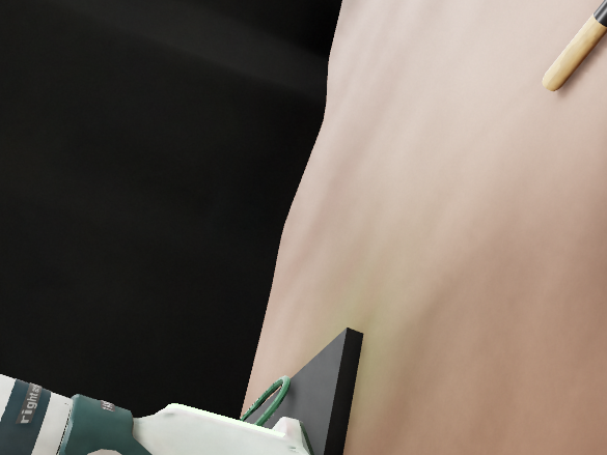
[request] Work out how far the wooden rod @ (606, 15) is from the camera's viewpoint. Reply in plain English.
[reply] 450 mm from the camera.
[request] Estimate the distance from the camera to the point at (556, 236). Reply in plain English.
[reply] 434 mm from the camera.
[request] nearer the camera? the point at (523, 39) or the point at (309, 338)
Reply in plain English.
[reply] I'd say the point at (523, 39).
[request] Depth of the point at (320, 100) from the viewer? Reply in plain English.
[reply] Somewhere near 995 mm.
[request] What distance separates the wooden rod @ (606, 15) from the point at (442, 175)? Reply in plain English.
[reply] Looks like 171 mm.
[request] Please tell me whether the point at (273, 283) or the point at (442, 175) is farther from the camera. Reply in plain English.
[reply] It's the point at (273, 283).
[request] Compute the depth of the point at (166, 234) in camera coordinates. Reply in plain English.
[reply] The point at (166, 234) sits about 890 mm away.
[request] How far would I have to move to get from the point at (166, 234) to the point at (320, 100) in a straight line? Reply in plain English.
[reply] It's about 223 mm.
